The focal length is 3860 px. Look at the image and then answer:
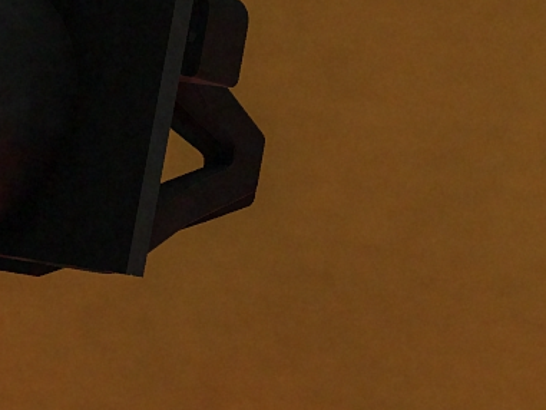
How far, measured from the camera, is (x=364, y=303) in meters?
0.961

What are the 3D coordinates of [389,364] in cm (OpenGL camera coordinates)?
(2.9, -4.0, -96.1)

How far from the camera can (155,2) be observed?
2.731 ft

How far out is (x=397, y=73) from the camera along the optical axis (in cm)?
95.0

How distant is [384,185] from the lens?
95.5 cm

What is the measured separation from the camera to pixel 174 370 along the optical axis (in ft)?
3.215

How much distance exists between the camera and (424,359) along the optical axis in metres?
0.958

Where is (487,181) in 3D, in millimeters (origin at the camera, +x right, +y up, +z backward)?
(53, 6, -946)

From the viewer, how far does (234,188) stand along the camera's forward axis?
36.47 inches

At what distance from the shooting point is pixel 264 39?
37.82 inches

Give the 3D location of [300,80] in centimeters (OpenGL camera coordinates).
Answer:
(0.7, 3.1, -95.9)

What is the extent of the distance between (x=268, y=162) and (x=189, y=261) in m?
0.033

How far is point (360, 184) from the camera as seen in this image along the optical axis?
37.69 inches
